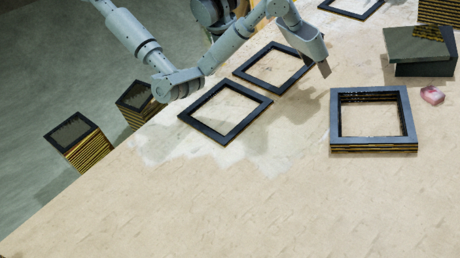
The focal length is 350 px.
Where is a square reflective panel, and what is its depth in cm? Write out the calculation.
Position in the image: (399, 44)
Endpoints: (386, 43), (443, 40)
Apparent span = √((443 − 386)² + (43 − 40)²) = 57 px
True span ≈ 15.9 cm
Depth = focal length × true span / apparent span = 350 × 15.9 / 57 = 97.6 cm
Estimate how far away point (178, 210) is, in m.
0.852
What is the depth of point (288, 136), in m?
0.964
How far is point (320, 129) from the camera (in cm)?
96.6
